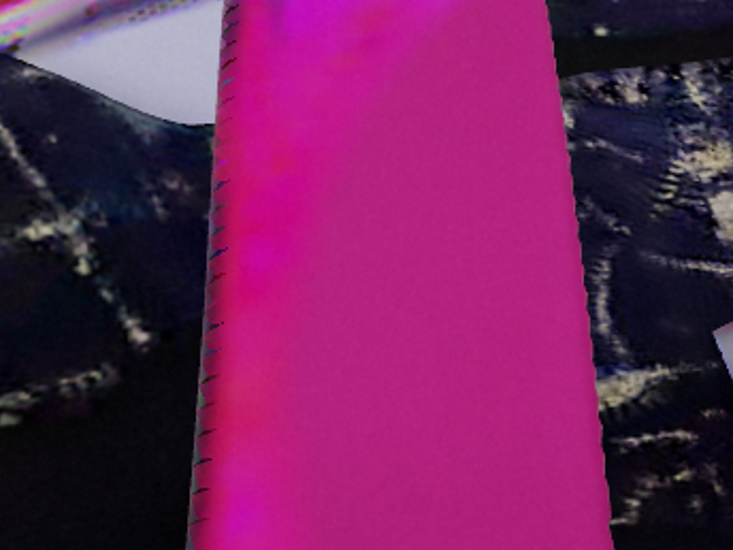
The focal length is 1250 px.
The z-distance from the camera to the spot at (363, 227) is 12.8 cm.
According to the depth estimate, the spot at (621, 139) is 22.7 cm from the camera.
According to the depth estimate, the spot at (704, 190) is 21.7 cm from the camera.
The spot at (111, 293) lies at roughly 22.2 cm from the camera.
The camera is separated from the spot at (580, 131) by 22.9 cm.
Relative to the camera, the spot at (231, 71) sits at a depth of 14.5 cm.
